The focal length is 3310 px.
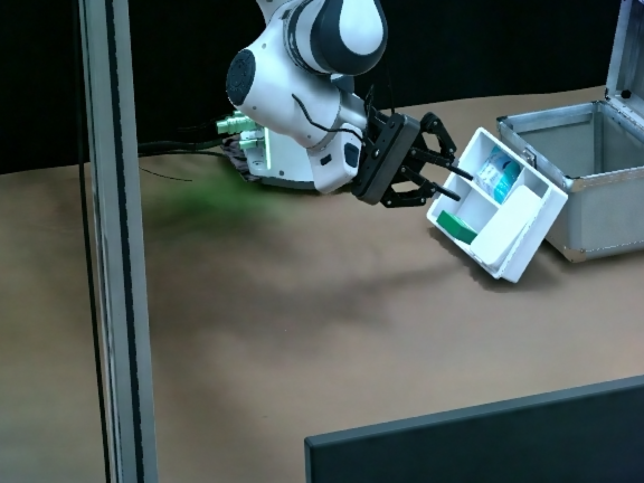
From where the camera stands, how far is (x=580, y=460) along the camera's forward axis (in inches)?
129.78

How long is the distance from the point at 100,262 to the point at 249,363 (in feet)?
1.992

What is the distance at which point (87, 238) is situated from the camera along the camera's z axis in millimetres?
3505

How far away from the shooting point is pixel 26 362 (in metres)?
4.115

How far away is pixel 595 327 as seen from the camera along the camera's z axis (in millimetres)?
4149

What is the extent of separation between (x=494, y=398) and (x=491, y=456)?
0.711 metres

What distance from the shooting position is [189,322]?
13.807 ft

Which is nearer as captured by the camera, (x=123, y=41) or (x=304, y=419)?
(x=123, y=41)

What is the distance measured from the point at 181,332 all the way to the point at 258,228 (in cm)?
34.4

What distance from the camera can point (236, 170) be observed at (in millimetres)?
4684

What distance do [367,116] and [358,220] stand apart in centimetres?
35.0

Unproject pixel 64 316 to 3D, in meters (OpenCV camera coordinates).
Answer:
(-0.330, 0.097, 4.239)

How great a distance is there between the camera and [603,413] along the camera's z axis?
3285mm

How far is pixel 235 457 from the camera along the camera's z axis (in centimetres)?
385.1

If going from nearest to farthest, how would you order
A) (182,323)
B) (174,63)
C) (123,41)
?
(123,41) → (182,323) → (174,63)

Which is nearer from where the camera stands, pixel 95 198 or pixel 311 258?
pixel 95 198

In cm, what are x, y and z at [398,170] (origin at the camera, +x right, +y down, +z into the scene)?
(9.9, -9.1, 426.1)
